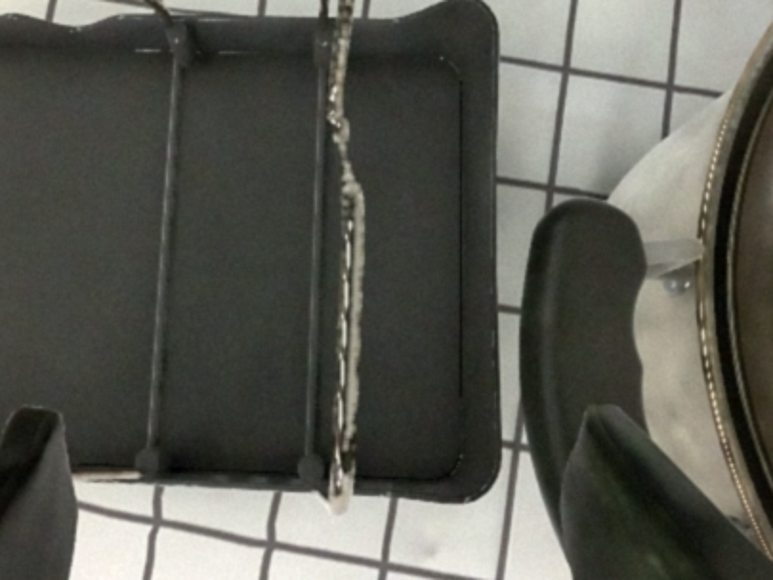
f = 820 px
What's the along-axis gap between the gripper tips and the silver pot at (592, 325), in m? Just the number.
0.034
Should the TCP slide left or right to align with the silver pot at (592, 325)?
right
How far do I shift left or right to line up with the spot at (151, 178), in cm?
left 4.7
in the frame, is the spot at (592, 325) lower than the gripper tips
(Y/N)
N
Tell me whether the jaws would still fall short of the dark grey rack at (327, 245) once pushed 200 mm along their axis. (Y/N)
N
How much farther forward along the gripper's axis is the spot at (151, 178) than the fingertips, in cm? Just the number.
15.4
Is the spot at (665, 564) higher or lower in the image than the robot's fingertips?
lower
